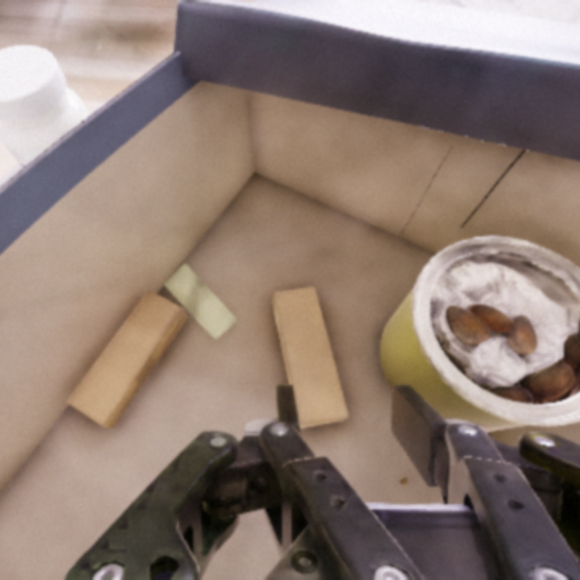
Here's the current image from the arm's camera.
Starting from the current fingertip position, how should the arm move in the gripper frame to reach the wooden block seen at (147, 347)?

3.9 in left / 0.4 in up / 1.9 in forward

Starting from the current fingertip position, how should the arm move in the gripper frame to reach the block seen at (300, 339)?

0.5 in left / 0.6 in up / 2.0 in forward

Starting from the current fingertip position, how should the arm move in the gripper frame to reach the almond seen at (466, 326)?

2.3 in right / 1.2 in up / 0.6 in forward

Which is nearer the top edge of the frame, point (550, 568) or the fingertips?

the fingertips

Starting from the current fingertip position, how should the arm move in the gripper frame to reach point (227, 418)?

2.1 in left / 1.1 in down / 1.6 in forward

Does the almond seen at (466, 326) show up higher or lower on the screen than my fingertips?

higher

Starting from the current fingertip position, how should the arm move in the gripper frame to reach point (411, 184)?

2.0 in right / 4.0 in up / 2.7 in forward

